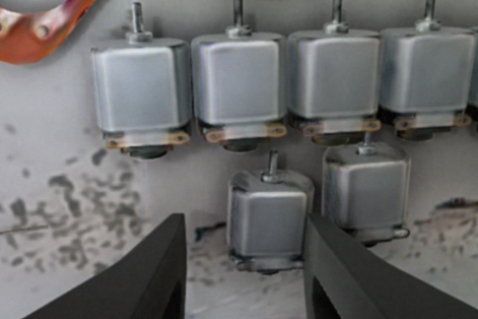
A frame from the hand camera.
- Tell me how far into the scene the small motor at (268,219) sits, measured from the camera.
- 11 cm
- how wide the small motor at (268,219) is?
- 2 cm
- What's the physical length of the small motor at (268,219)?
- 3 cm
